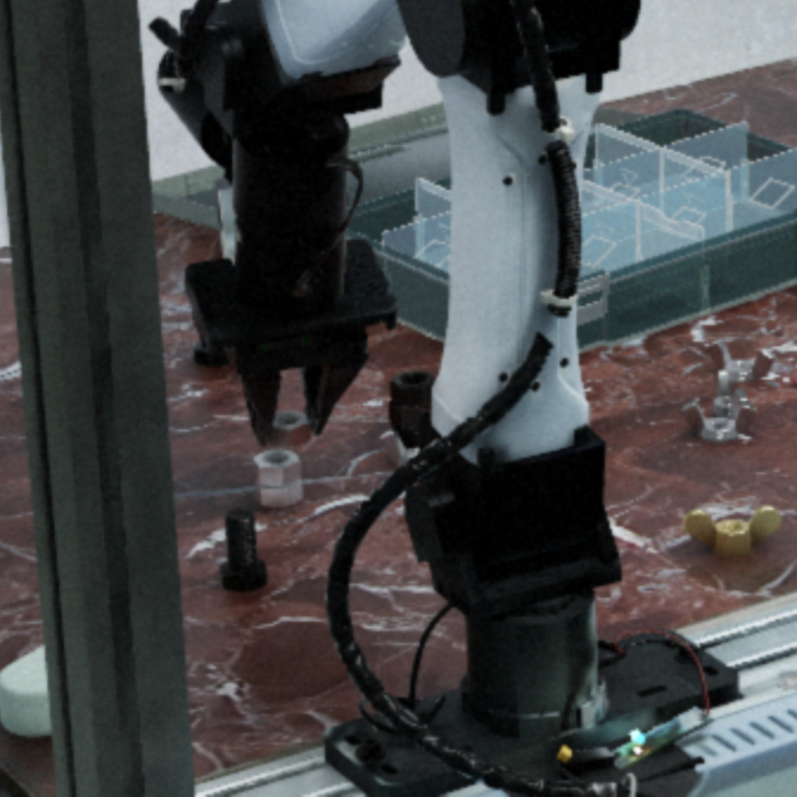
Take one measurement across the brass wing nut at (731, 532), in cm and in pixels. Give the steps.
Actual size ~ 4.5 cm
Edge pixels: (690, 535), (775, 529)
Size in the image = sqrt((775 - 690)**2 + (535 - 529)**2) = 85 px
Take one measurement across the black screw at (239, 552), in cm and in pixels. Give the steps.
Actual size ~ 4.4 cm
Edge pixels: (233, 510), (246, 592)
Size in the image = sqrt((246 - 233)**2 + (592 - 510)**2) = 83 px
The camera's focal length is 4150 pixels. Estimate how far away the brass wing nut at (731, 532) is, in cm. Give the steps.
Depth = focal length * actual size / size in the image = 4150 * 4.5 / 85 = 219.7 cm
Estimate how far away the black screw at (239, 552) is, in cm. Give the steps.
Depth = focal length * actual size / size in the image = 4150 * 4.4 / 83 = 220.0 cm
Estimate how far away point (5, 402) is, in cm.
242.4
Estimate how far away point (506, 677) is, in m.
1.97
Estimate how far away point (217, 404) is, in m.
2.41
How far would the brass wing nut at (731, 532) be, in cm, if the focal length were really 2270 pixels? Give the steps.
Depth = focal length * actual size / size in the image = 2270 * 4.5 / 85 = 120.2 cm
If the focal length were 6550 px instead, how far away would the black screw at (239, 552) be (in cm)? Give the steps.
Depth = focal length * actual size / size in the image = 6550 * 4.4 / 83 = 347.2 cm
